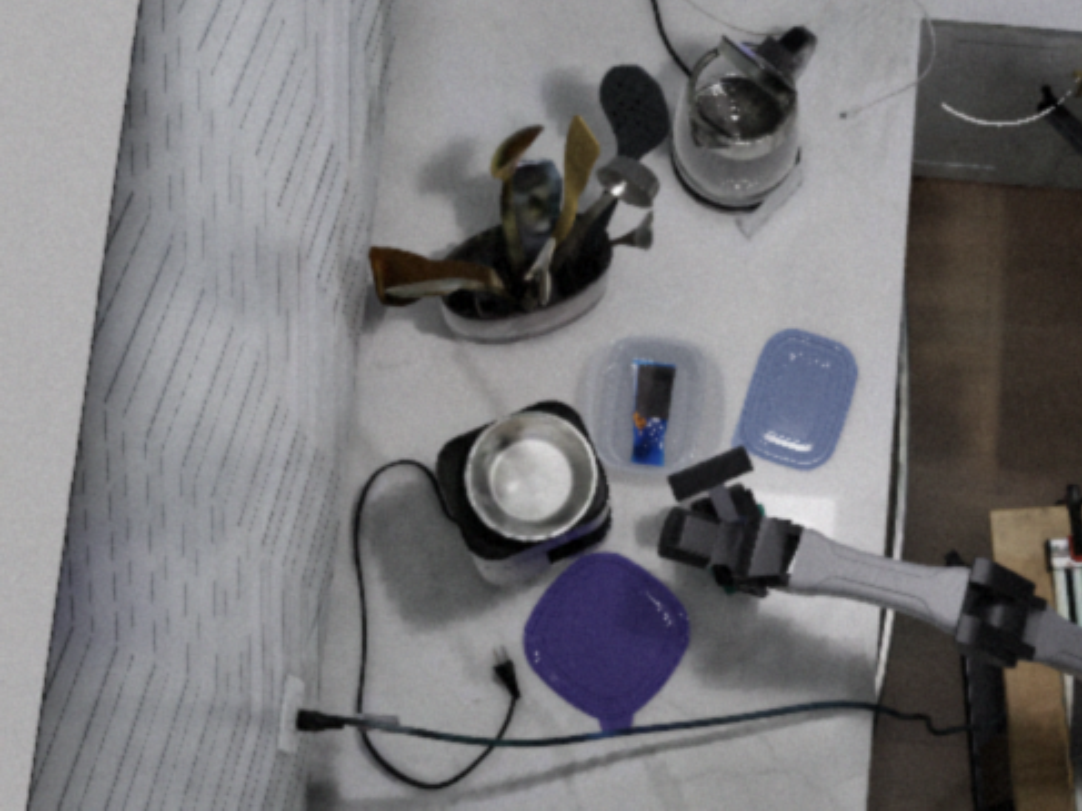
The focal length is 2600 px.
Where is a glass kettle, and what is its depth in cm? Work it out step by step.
Pixel: (736, 114)
Opposite edges: (677, 101), (801, 122)
Size in the image = √((801 − 677)² + (122 − 101)²) = 126 px
Real size ≈ 14.3 cm
Depth = focal length × real size / size in the image = 2600 × 14.3 / 126 = 295.1 cm
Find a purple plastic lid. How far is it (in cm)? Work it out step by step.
Pixel: (625, 612)
Opposite edges: (557, 694), (655, 577)
Size in the image = √((655 − 557)² + (694 − 577)²) = 153 px
Real size ≈ 17.3 cm
Depth = focal length × real size / size in the image = 2600 × 17.3 / 153 = 294.0 cm
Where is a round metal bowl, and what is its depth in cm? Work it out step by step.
Pixel: (523, 454)
Opposite edges: (464, 475), (597, 475)
Size in the image = 597 − 464 = 133 px
Real size ≈ 14.0 cm
Depth = focal length × real size / size in the image = 2600 × 14.0 / 133 = 273.7 cm
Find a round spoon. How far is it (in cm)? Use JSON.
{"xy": [501, 161], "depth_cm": 281.2}
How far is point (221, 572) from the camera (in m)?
2.254
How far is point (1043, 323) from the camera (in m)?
4.029
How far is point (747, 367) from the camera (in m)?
3.070
